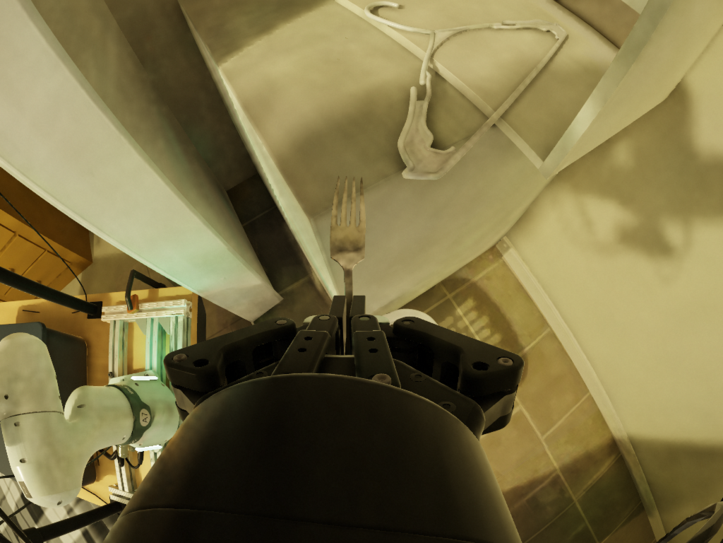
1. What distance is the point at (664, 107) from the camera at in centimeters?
34.3 cm.
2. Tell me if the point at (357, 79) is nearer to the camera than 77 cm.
Yes.
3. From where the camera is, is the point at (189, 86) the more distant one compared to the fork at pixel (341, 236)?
Yes.
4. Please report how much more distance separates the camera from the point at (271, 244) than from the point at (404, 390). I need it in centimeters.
108.4 cm.
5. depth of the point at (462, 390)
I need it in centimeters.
9.6 cm.
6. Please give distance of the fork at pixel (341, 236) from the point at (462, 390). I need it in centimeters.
13.8 cm.
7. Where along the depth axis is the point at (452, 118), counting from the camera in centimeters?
29.4 cm.
